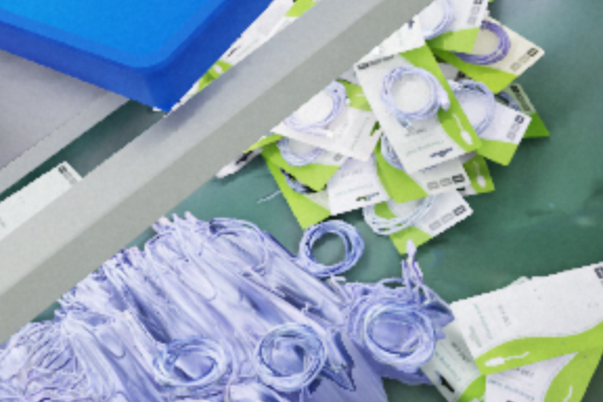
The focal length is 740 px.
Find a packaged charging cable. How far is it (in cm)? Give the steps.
Location: (407, 97)
Edge pixels: (381, 126), (451, 88)
Size in pixels = √((451 - 381)² + (126 - 88)²) = 80 px
Real size ≈ 10.4 cm
Depth = focal length × real size / size in pixels = 740 × 10.4 / 80 = 96.2 cm
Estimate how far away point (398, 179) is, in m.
0.937
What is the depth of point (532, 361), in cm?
79.4
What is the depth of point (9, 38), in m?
0.551
